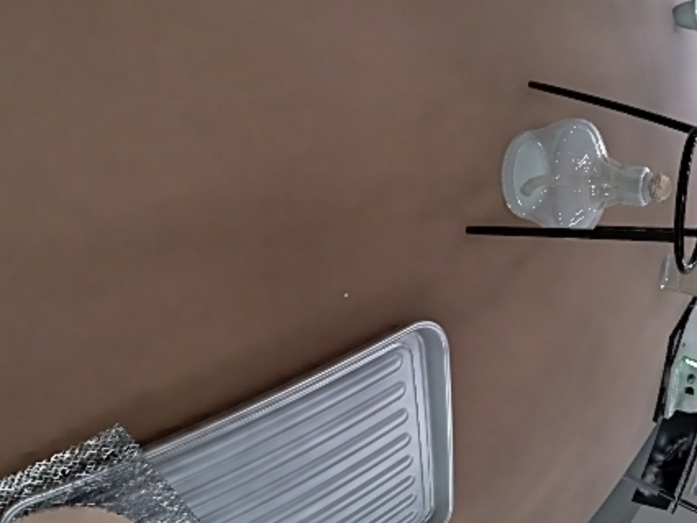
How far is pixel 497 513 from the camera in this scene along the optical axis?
403 mm

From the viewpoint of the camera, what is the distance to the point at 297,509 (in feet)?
0.792

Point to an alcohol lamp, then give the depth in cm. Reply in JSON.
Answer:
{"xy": [543, 174], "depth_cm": 25.1}

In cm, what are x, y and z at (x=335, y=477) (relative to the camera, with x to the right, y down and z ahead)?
(-0.7, 12.7, 25.4)

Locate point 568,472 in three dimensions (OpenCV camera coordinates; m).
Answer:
(0.274, 0.262, 0.496)

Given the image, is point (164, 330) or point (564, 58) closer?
point (164, 330)

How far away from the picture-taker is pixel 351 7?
0.666 feet

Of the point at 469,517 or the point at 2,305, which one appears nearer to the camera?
the point at 2,305

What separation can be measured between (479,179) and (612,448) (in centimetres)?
56.5

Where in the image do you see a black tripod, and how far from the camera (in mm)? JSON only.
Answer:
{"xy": [673, 236], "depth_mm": 193}

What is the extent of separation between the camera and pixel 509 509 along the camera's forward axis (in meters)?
0.417

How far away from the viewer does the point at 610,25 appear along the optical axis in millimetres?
364

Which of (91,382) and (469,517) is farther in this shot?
(469,517)

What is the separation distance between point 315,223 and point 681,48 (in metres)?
0.663

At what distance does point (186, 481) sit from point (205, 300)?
0.091 m

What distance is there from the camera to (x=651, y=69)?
44.2 centimetres

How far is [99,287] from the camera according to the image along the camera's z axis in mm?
163

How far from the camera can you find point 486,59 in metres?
0.264

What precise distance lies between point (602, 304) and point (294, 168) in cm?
38.0
